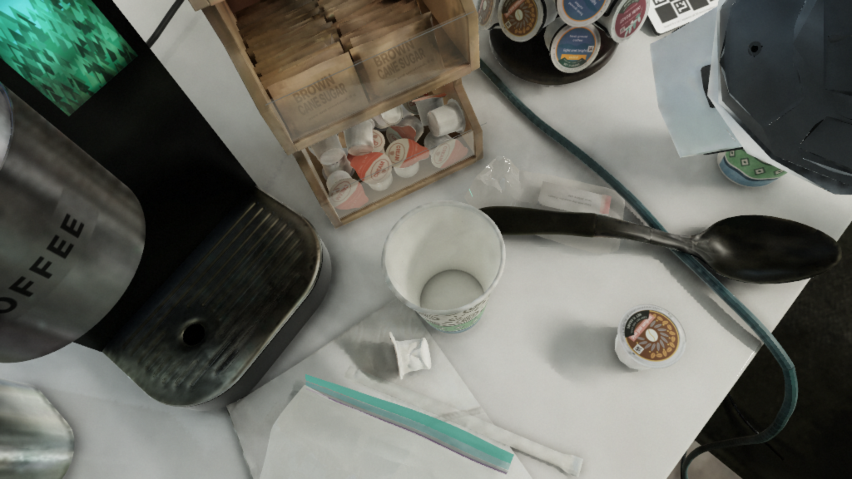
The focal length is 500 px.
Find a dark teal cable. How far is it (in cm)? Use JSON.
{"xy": [789, 407], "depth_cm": 43.1}
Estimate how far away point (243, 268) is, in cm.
45.5
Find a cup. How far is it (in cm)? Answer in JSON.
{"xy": [439, 278], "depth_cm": 46.6}
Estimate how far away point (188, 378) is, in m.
0.417
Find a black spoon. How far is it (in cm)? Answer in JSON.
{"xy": [763, 261], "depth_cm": 44.3}
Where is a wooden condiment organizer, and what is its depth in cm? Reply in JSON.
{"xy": [434, 64], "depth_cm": 38.6}
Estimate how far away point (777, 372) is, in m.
1.195
